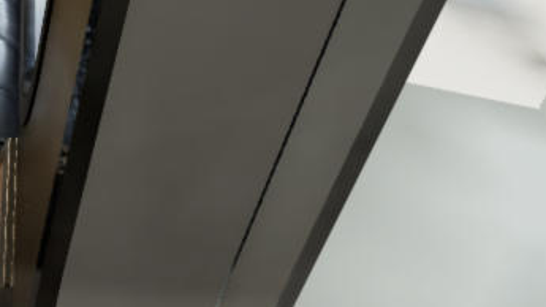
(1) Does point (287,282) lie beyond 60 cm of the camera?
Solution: Yes
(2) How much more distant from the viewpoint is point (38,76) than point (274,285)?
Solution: Approx. 22.7 cm
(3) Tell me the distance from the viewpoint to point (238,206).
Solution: Approx. 73.0 cm
